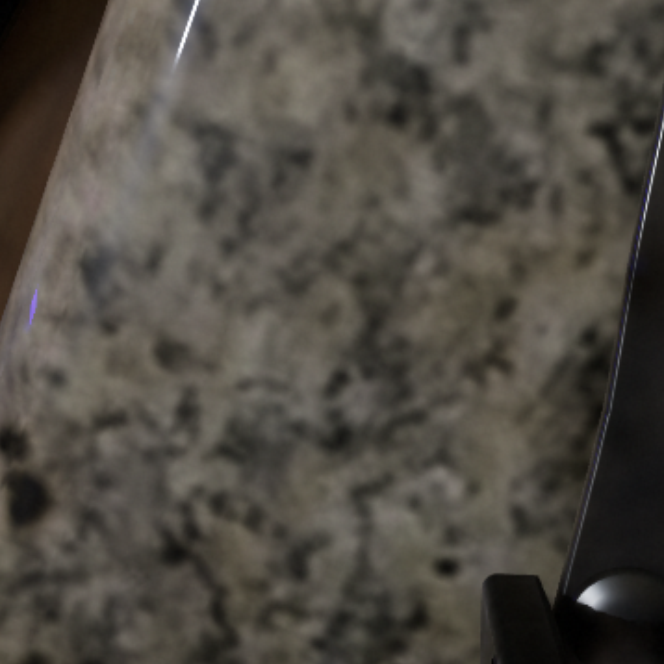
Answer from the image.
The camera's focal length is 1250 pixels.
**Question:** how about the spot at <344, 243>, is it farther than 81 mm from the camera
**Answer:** Yes

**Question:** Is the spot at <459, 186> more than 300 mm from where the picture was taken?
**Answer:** No

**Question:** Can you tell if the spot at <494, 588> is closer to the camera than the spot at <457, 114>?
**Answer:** Yes

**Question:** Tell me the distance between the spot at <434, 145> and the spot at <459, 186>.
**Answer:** ~7 mm

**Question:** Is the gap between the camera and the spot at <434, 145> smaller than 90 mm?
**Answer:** No

